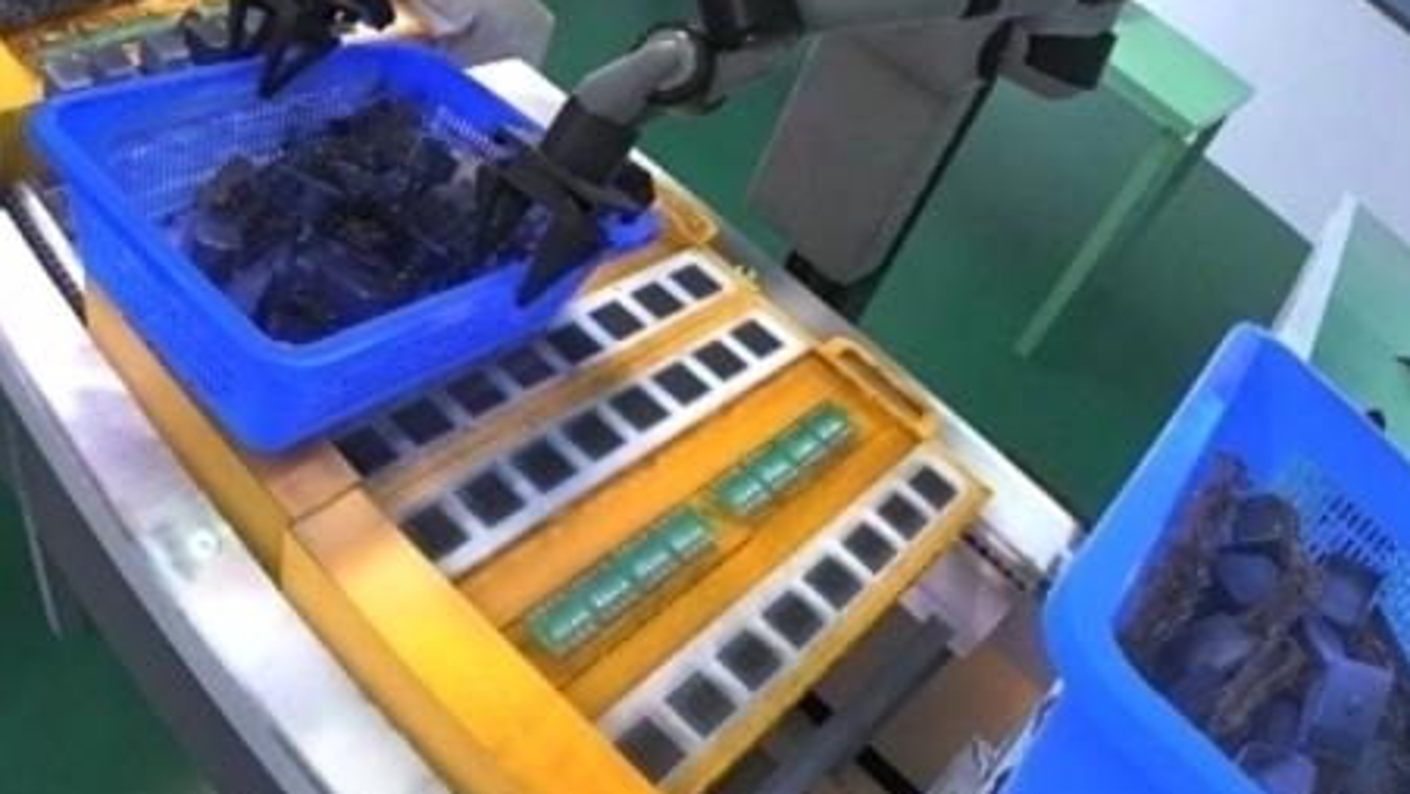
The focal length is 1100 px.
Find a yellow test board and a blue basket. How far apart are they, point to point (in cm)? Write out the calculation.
Yellow test board: pixel (579, 651), depth ≈ 75.7 cm
Blue basket: pixel (186, 273), depth ≈ 60.9 cm
Gap across the image ≈ 33.3 cm
Depth gap = 75.7 - 60.9 = 14.8 cm
Straight-line distance = √(gap across the image² + depth gap²) = √(33.3² + 14.8²) = 36.4 cm
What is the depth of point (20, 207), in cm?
89.3
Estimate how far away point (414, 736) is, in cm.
69.4
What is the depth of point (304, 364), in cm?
60.0
